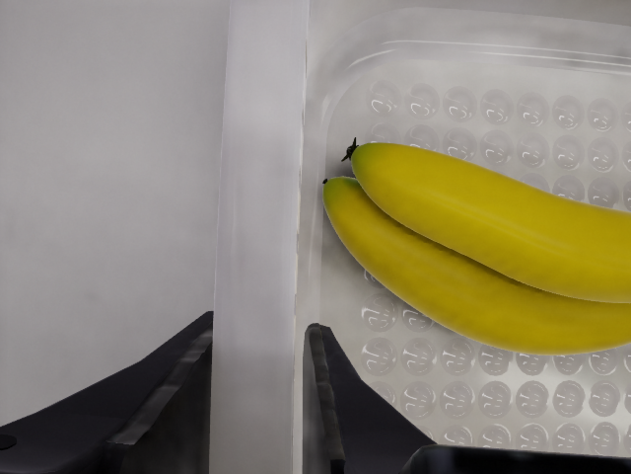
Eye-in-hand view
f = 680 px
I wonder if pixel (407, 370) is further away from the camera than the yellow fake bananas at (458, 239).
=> yes
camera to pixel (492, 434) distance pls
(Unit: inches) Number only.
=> 10.9
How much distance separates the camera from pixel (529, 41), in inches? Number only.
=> 11.3
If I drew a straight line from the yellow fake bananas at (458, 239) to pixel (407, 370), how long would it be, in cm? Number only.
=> 7.4
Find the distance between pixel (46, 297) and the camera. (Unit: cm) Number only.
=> 27.1
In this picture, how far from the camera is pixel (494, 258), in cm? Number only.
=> 22.2
